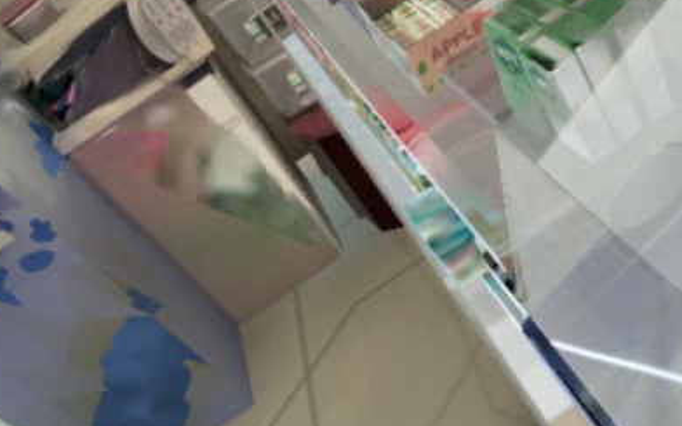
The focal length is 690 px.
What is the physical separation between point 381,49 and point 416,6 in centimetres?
4.2

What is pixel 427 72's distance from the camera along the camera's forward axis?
1.528 feet

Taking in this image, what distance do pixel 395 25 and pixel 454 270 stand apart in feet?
0.632

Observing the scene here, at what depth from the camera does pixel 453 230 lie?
20.74 inches

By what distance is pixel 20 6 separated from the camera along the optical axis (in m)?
2.086

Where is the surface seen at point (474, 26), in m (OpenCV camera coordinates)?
(0.089, -0.123, 0.458)

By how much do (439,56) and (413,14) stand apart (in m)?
0.083

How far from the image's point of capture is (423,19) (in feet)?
1.694

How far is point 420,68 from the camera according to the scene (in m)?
0.464

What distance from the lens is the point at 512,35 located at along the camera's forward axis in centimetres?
34.2

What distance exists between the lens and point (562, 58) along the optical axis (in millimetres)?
308

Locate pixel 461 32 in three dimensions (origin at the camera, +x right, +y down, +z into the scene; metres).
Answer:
(0.081, -0.120, 0.458)

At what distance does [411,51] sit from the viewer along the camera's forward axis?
45.8 centimetres

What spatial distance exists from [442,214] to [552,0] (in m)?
0.226

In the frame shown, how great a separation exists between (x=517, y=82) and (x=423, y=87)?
11.1cm

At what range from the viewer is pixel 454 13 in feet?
1.638

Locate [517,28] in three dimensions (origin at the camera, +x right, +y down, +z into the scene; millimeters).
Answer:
(89, -92, 344)
